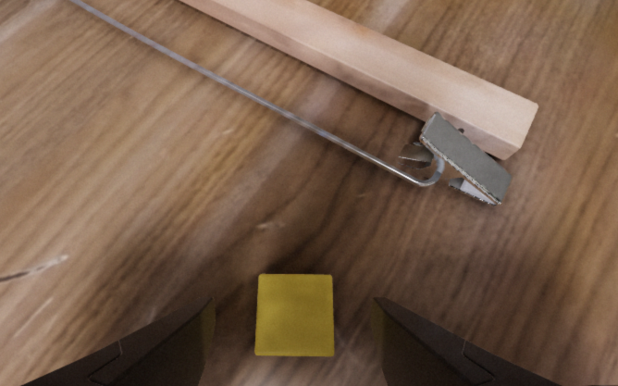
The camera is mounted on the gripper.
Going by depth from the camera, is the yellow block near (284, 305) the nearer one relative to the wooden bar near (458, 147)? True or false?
True
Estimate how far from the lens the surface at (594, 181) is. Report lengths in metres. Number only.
0.156
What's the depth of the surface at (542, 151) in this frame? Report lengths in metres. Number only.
0.162
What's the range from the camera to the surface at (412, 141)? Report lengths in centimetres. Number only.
16.1
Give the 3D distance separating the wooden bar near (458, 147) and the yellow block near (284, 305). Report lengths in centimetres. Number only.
9.6
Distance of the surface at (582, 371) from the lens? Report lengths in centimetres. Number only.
12.7
